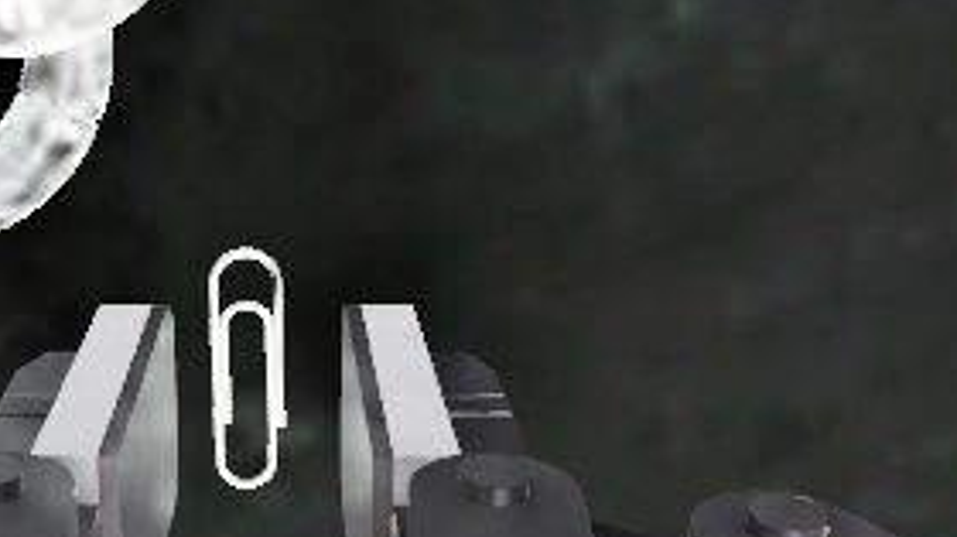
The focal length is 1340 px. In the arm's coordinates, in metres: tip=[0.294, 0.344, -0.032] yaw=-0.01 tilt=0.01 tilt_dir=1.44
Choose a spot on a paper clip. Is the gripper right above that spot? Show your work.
Paper clip: pixel (271, 367)
Spot straight below the gripper: (260, 362)
Offset right in the image ~ 0.001 m
Offset up in the image ~ 0.000 m
Image right, in the arm's axes = (cos(yaw), sin(yaw)) = (cos(-0.01), sin(-0.01)) = (1.000, -0.010)
Image up, in the arm's axes = (-sin(yaw), cos(yaw)) = (0.010, 1.000)
Move = offset right * image right + offset up * image up = 0.001 * (1.000, -0.010) + 0.000 * (0.010, 1.000) = (0.001, 0.000) m
Target = tip + move = (0.294, 0.344) + (0.001, 0.000) = (0.295, 0.344) m
Distance to move = sqrt(0.001**2 + 0.000**2) = 0.001 m
Lined up (within 0.02 m)? 0.001 < 0.02, so yes
